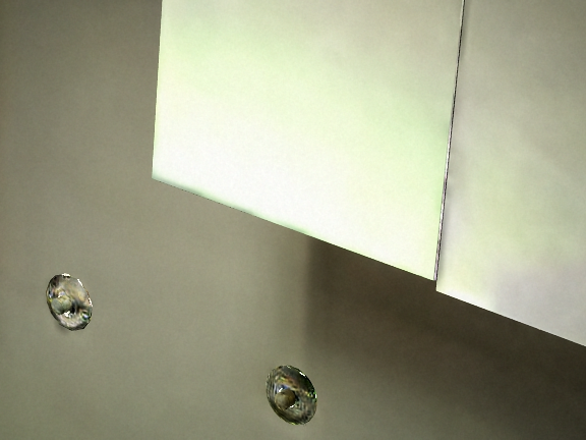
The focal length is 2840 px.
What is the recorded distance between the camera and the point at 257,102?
9.870ft

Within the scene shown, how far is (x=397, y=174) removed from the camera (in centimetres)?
292.6

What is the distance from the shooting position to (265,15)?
296.6 centimetres

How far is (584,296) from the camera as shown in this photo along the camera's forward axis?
111.40 inches

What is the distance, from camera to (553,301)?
2.854 metres

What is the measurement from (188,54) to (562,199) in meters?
0.473

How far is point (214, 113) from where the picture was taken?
120.10 inches

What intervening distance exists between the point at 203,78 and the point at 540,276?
0.445 metres

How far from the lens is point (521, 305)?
2880 millimetres

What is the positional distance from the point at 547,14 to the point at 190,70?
46.8 centimetres

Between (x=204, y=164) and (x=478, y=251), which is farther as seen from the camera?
(x=204, y=164)

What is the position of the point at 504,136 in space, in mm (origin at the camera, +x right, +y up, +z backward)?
(210, 83, -2829)

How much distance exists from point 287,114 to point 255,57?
0.069 m

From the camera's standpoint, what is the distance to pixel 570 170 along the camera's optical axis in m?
2.793

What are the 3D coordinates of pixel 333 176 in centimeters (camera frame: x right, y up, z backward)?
(4.2, 4.5, -297.8)

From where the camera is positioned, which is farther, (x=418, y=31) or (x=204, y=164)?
(x=204, y=164)

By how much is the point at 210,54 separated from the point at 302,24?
0.135 metres

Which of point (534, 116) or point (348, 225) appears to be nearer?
point (534, 116)

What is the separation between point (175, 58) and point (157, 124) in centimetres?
8.6

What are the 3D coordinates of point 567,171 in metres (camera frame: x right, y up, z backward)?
(0.270, 0.048, -2.795)

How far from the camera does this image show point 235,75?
3016mm
